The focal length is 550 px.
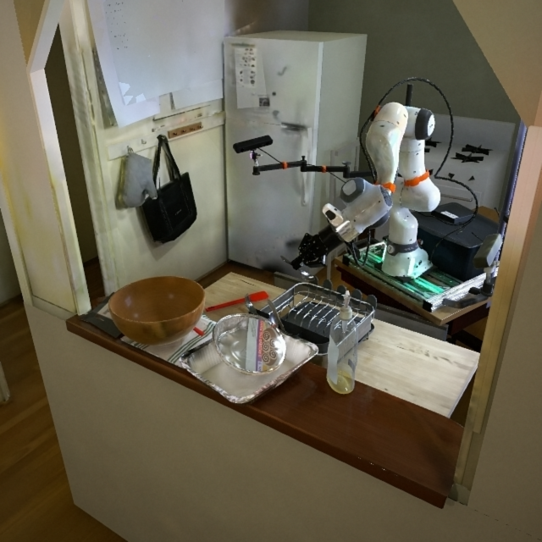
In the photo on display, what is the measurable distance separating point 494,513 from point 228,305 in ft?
3.985

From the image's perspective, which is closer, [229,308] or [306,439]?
[306,439]

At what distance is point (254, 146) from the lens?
7.558ft

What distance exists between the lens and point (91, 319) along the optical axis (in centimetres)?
173.1

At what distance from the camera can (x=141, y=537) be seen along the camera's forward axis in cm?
216.1

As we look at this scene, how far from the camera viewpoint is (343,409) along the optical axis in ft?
4.532

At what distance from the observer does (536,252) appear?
88.4 cm

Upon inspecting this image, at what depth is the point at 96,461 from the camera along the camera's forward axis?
210.9 centimetres

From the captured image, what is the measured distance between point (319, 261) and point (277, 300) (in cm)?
35.7

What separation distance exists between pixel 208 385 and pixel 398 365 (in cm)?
68.4

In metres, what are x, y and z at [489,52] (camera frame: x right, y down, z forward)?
(0.325, -0.325, 0.818)

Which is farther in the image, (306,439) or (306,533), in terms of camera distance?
(306,533)

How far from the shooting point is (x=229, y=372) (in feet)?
4.954

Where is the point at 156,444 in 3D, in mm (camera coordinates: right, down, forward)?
(-377, 569, 1803)

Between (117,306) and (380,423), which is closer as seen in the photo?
(380,423)

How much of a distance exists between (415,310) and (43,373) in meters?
1.436

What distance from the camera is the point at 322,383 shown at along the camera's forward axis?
57.98 inches

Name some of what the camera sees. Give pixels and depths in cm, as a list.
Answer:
- wooden bowl (152, 309): 172.0 cm
- clear pump bottle (340, 370): 139.9 cm
